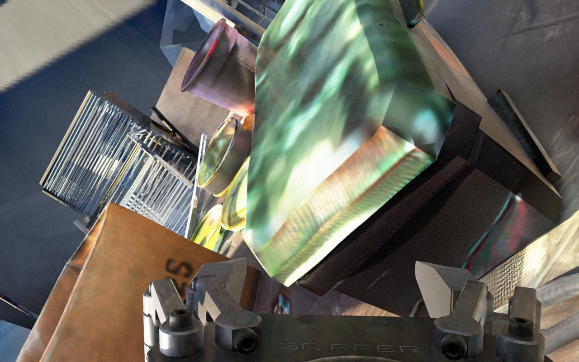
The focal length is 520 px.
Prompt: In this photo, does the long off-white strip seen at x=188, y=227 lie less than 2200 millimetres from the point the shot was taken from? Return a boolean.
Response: True

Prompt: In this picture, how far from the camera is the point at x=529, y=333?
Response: Maybe 113 millimetres.

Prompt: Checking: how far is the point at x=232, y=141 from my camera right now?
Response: Roughly 822 millimetres from the viewpoint.

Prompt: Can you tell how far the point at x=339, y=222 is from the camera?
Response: About 271 millimetres.

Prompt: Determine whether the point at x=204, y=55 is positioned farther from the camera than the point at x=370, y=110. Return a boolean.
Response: True

